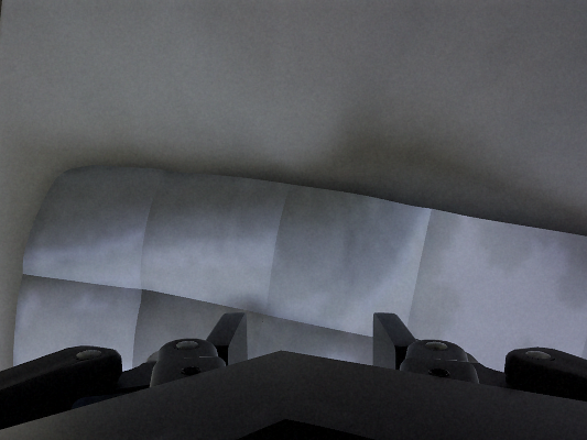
**Question:** From where this photo was taken, how far away is the spot at pixel <204, 171>?
**Answer:** 22.4 centimetres

**Question:** distance from camera to the spot at pixel <41, 233>?
**Answer:** 22.3 centimetres

**Question:** what is distance of the spot at pixel <2, 120> to the camera
**Answer:** 25.1 centimetres

**Question:** Need the farther of the spot at pixel <535, 272> and the spot at pixel <19, 44> from the camera.
**Answer:** The spot at pixel <19, 44>

**Question:** Say the depth of the spot at pixel <373, 217>.
**Answer:** 19.3 centimetres

